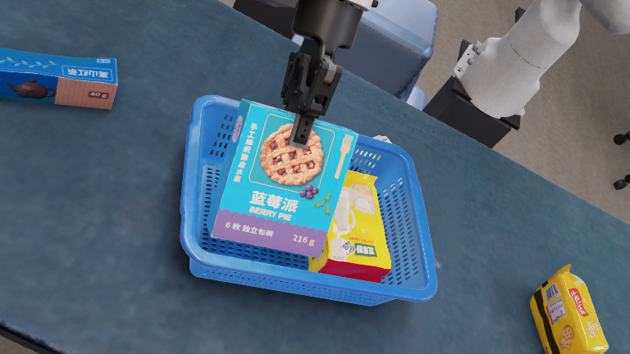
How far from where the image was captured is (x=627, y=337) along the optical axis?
42.88 inches

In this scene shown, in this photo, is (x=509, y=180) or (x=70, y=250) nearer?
(x=70, y=250)

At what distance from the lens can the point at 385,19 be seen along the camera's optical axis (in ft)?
4.271

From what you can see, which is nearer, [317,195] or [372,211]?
[317,195]

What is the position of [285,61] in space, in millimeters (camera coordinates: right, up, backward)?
(-53, 210, -1126)

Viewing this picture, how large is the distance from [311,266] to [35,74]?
1.462ft

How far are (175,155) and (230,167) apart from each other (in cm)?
22.0

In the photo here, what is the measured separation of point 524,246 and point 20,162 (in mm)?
832

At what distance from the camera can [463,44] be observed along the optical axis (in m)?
1.427

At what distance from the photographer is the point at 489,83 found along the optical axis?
1280 millimetres

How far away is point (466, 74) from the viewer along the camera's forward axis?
4.321 feet

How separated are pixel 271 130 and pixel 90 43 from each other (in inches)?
16.27

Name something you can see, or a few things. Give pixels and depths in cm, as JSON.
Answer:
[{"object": "light blue box", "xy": [257, 191], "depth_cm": 71.8}, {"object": "long blue box", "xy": [33, 79], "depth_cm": 81.0}, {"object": "yellow biscuit pack", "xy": [578, 321], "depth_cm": 92.9}, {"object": "blue basket", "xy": [204, 109], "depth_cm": 83.0}]

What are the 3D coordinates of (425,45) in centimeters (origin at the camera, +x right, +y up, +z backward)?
(23.4, 28.0, -131.5)

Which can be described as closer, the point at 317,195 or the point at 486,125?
the point at 317,195

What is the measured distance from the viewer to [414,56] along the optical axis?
132.1 centimetres

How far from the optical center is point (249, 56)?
109.3 cm

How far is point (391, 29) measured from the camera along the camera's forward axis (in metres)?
1.301
